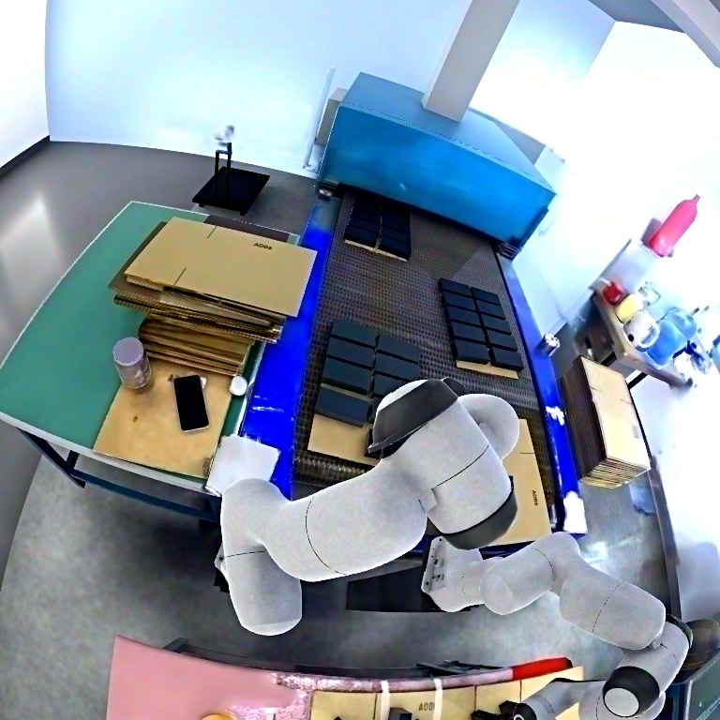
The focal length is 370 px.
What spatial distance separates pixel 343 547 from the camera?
341 millimetres

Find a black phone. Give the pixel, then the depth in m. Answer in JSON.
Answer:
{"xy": [189, 413], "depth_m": 0.908}

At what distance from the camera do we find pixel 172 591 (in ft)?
4.080

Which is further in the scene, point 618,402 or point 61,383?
point 618,402

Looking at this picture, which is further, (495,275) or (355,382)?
(495,275)

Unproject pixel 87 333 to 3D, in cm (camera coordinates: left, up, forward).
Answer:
(87.1, 8.5, 95.5)

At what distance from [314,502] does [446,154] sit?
1.745 m

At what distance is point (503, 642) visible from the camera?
1469 millimetres

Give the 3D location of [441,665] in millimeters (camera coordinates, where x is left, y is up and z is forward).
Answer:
(-366, -1378, 1237)

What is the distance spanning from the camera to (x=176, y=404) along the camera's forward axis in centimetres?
92.2

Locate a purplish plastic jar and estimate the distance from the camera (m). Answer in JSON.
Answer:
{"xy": [135, 374], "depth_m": 0.853}

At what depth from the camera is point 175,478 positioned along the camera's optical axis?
81.5 cm

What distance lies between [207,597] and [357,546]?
1.437 metres

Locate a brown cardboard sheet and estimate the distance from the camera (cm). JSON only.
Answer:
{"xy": [270, 289], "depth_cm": 94.5}

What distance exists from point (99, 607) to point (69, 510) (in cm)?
47.7

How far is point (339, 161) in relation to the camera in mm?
1667

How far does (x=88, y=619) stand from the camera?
3.312 ft

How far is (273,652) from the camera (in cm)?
121.8

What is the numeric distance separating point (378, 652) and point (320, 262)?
1775 mm

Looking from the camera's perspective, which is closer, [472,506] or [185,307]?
[472,506]

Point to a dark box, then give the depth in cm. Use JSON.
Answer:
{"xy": [347, 379], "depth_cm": 113.7}
